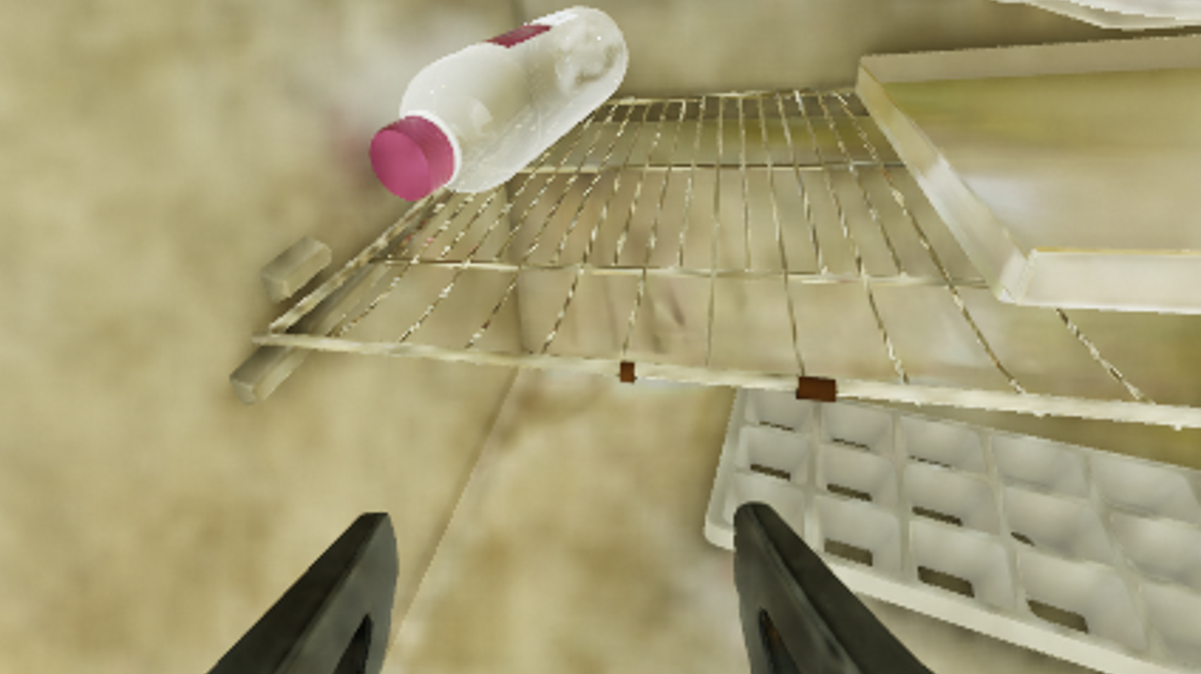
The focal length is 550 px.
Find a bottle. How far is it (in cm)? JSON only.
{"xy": [480, 86], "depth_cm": 22.1}
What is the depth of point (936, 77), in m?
0.30
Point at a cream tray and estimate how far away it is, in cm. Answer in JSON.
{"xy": [1182, 174], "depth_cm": 18.4}
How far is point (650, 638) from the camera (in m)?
0.25
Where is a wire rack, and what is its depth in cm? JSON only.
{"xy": [1174, 414], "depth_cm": 10.6}
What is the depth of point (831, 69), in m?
0.34
